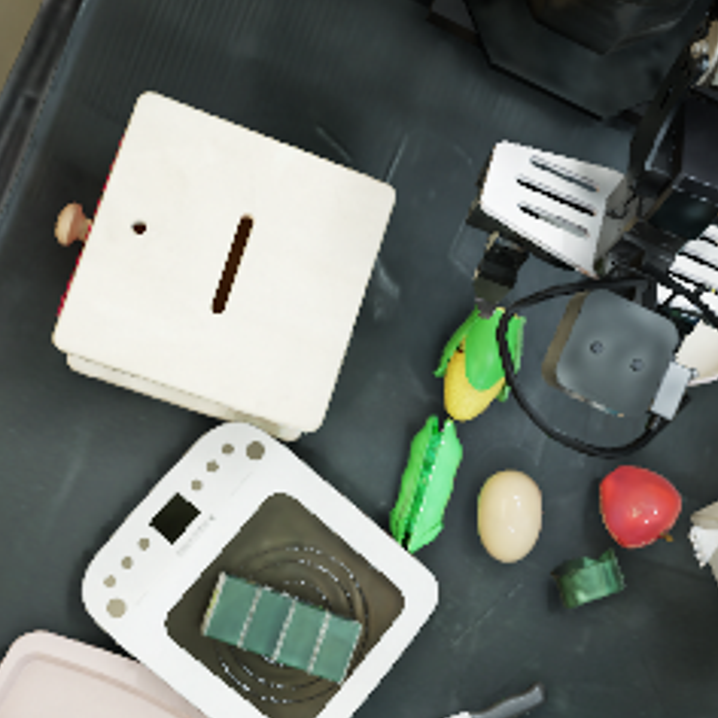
Looking at this photo, what's the depth of pixel column 314, row 372?
Answer:
674mm.
How far back from the lens is the white box at column 269, row 238?
Answer:
678mm.
Let me know whether the green vegetable at column 427, row 451 is farther from the camera than 1000mm.
Answer:
No.
In terms of distance to the camera, which is greater: pixel column 196, row 354 or pixel column 503, row 10?
Answer:
Pixel column 503, row 10.
If I'm looking through this camera, how far away is pixel column 257, row 448?
Answer:
742mm.
Estimate depth: pixel column 263, row 460.
Answer:
740mm.
Tell me how far into the scene pixel column 564, row 689 sits, measured from the camera.
Answer:
791mm.
